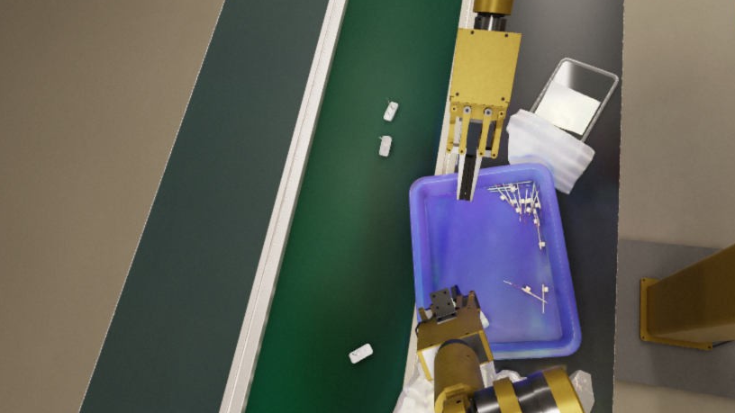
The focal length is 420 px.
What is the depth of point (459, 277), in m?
0.774
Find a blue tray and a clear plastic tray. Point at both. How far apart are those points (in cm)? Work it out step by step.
Blue tray: at (519, 324), depth ~ 73.0 cm
Clear plastic tray: at (567, 71), depth ~ 86.4 cm
Gap in the image plane ~ 50.1 cm
Depth gap = 86.4 - 73.0 = 13.4 cm
Distance = sqrt(gap in the image plane**2 + depth gap**2) = sqrt(50.1**2 + 13.4**2) = 51.9 cm
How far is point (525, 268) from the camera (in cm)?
75.7
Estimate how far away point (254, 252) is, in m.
0.877
